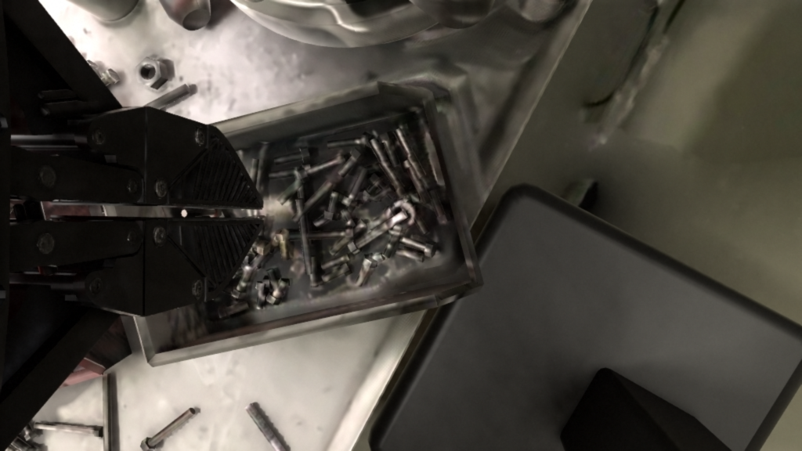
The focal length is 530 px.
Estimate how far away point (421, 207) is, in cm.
26.2
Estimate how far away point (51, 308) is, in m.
0.113
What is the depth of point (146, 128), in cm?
13.0
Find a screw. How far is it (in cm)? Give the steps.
Position in the image: (355, 244)
Edge pixels: (350, 250), (405, 212)
Size in the image = √((405 - 350)² + (250 - 212)²) = 67 px
True size ≈ 3.4 cm
Depth = focal length × true size / size in the image = 530 × 3.4 / 67 = 26.9 cm
